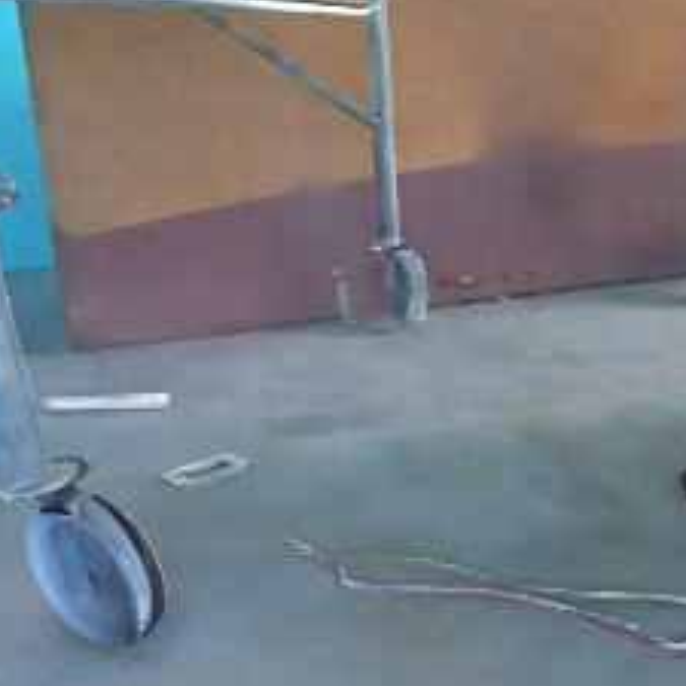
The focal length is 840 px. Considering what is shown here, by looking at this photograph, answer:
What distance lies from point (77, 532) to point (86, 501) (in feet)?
0.13

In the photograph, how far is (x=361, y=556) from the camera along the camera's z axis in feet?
2.94

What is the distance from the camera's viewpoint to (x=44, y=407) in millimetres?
1473

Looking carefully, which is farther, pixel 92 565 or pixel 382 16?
pixel 382 16

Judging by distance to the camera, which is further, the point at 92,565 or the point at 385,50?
the point at 385,50

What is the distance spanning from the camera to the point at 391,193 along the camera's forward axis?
1774 mm

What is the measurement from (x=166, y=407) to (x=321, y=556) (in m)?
0.62

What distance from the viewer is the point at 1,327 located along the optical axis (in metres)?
0.71

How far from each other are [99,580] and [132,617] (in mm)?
49

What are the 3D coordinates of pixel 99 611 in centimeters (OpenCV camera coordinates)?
(-23.7, 25.8, 78.0)

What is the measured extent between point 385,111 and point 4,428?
1.19 m

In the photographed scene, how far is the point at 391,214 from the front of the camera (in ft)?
5.85

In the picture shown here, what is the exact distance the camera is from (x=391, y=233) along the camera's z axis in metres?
1.79

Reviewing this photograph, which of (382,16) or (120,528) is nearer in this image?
(120,528)

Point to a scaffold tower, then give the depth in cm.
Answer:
(129, 596), 74.6 cm

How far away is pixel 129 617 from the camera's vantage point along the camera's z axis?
756 millimetres

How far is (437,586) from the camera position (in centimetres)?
82.3

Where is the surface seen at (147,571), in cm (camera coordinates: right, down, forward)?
(-17.4, 20.3, 72.3)
